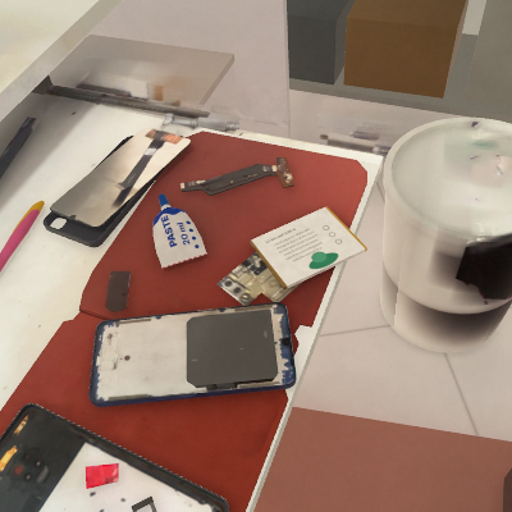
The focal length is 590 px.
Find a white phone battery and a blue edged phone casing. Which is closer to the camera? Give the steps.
White phone battery: at (312, 236), depth ≈ 53.5 cm
Blue edged phone casing: at (205, 350), depth ≈ 47.0 cm
Depths: 47.0 < 53.5
Closer to the camera: blue edged phone casing
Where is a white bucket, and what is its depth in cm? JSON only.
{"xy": [502, 181], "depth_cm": 109.3}
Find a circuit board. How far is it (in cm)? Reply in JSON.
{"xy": [247, 287], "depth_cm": 51.2}
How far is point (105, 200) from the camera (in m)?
0.59
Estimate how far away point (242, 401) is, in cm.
44.8
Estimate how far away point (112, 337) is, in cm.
48.8
